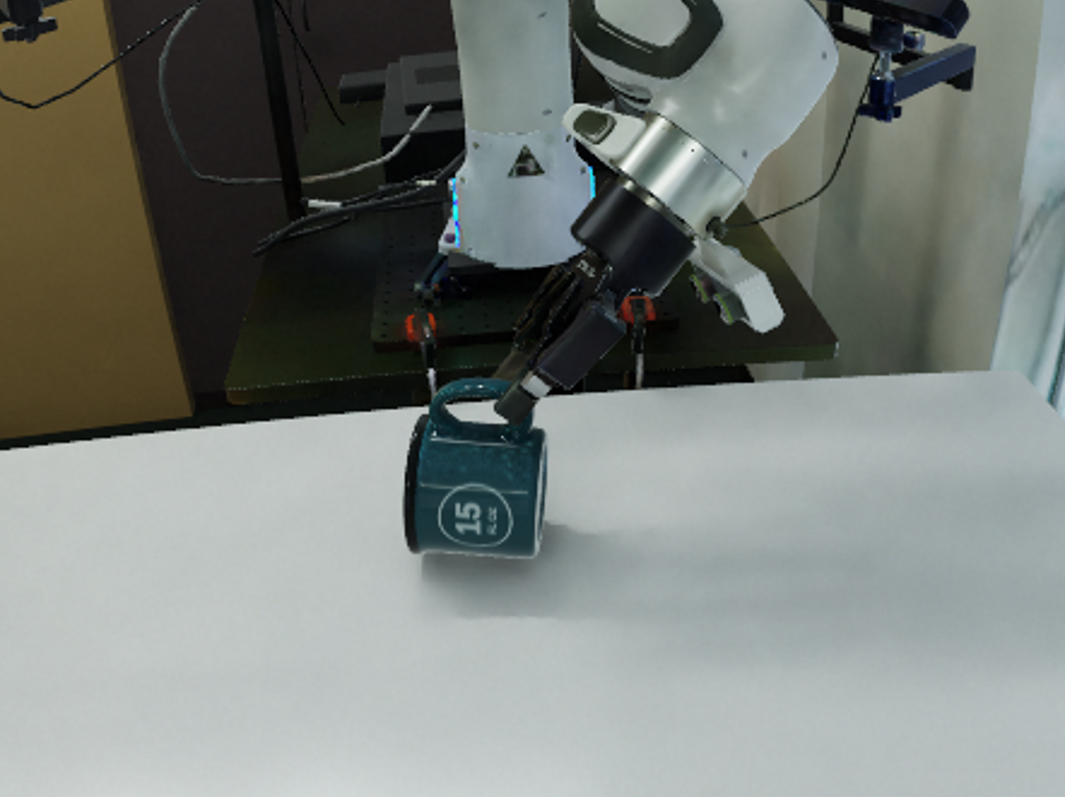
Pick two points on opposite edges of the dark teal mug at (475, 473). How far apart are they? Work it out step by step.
Physical size ≈ 12.4 cm
Endpoints: (471, 553), (480, 378)
Size in pixels = √((480 − 471)² + (553 − 378)²) = 175 px
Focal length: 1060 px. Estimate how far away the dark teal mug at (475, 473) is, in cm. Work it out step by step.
Distance = focal length × physical size ÷ size in pixels = 1060 × 12.4 ÷ 175 = 75.1 cm
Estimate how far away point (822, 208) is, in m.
2.006
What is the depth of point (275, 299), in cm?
114.3
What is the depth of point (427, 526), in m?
0.739
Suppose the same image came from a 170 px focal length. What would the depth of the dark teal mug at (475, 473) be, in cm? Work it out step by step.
Distance = focal length × physical size ÷ size in pixels = 170 × 12.4 ÷ 175 = 12.0 cm
